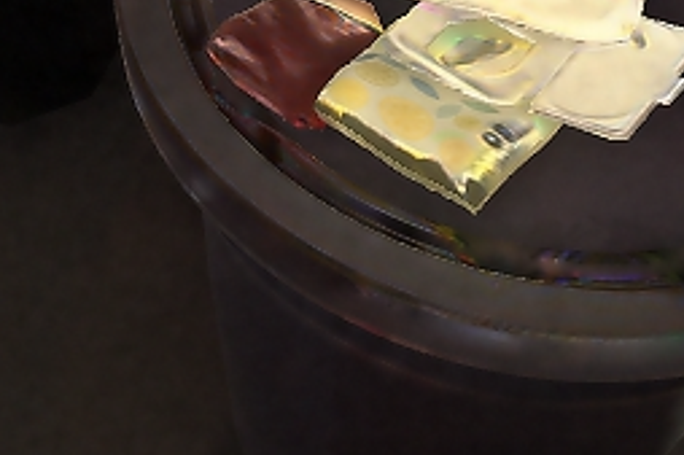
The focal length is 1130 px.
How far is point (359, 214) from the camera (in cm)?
54.2
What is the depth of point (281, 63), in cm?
57.6
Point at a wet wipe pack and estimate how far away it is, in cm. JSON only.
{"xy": [459, 84], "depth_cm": 54.5}
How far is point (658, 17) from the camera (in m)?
0.643
